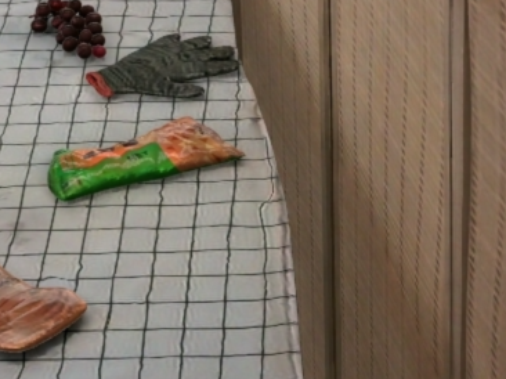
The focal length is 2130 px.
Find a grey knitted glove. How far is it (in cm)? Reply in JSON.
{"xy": [162, 80], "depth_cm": 245.2}
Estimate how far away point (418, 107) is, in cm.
215.3
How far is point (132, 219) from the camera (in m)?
2.209
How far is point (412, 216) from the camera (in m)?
2.223
